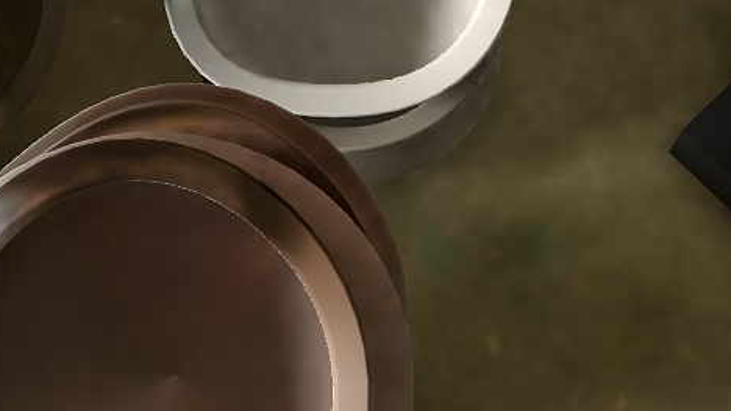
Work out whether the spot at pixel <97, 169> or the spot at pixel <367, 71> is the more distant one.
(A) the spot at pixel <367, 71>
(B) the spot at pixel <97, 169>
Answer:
(A) the spot at pixel <367, 71>
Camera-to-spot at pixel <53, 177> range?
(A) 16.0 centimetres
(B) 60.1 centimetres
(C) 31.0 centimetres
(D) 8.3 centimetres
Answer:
(C) 31.0 centimetres
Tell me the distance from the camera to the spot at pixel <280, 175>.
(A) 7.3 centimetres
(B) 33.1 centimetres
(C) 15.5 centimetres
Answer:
(B) 33.1 centimetres
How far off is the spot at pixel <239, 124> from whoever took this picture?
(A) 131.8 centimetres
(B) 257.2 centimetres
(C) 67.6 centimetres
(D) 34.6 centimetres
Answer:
(D) 34.6 centimetres
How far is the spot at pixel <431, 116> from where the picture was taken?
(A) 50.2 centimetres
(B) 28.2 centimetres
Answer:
(A) 50.2 centimetres
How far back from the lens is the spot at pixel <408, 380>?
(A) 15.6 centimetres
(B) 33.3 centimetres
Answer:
(B) 33.3 centimetres
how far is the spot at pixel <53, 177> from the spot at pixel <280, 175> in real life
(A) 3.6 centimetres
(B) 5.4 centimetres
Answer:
(B) 5.4 centimetres
